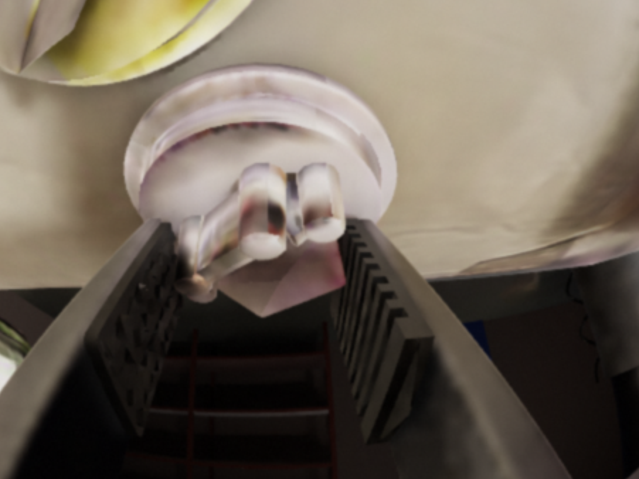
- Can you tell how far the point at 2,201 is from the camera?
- 2.7 in.
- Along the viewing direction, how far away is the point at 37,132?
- 2.2 in.
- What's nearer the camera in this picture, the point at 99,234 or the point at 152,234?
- The point at 152,234.
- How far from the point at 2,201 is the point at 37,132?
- 1.6 in.
